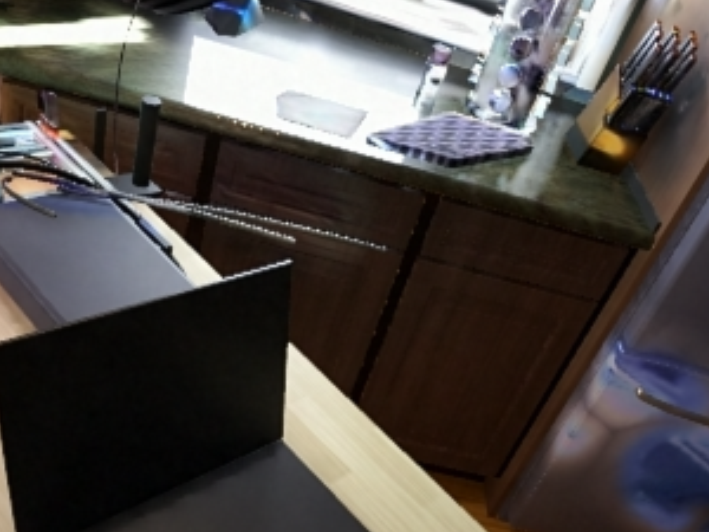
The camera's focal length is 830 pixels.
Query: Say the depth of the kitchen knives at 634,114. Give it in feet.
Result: 5.8 feet
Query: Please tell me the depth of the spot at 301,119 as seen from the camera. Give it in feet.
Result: 5.5 feet
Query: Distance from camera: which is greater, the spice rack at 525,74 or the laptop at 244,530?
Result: the spice rack
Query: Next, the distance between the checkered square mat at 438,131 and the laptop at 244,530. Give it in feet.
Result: 3.5 feet
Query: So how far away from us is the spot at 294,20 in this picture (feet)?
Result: 7.0 feet
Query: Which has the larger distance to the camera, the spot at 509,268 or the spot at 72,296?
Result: the spot at 509,268
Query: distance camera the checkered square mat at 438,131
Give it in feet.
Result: 5.8 feet
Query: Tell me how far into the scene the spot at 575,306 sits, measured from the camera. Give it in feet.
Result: 6.0 feet
